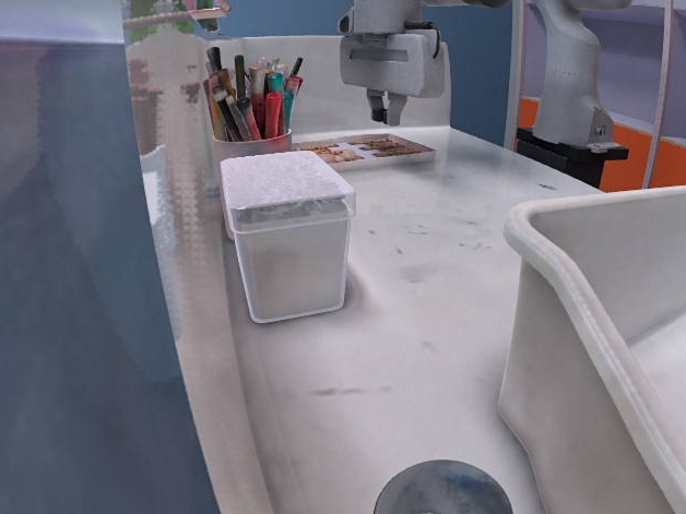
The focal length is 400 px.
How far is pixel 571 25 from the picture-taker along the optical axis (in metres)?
0.585

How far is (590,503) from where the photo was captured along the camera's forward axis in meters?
0.100

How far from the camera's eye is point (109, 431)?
29.5 cm

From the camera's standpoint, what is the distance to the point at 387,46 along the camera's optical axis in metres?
0.441

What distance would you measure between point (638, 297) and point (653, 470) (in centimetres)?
18.3

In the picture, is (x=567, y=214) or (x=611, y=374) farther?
(x=567, y=214)

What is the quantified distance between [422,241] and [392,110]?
0.219m

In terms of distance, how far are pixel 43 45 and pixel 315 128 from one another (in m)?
0.575

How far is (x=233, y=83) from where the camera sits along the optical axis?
57.4 centimetres

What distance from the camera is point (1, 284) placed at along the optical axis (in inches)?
6.65

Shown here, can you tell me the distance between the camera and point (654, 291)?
0.692ft

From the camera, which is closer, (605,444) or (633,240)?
(605,444)

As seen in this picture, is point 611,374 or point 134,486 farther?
point 134,486

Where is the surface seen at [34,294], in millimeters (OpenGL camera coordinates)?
(-205, -26, -211)

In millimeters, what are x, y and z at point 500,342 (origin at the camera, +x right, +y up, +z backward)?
(99, -54, -236)

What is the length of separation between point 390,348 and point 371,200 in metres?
0.238

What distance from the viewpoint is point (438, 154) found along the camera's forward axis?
623 mm
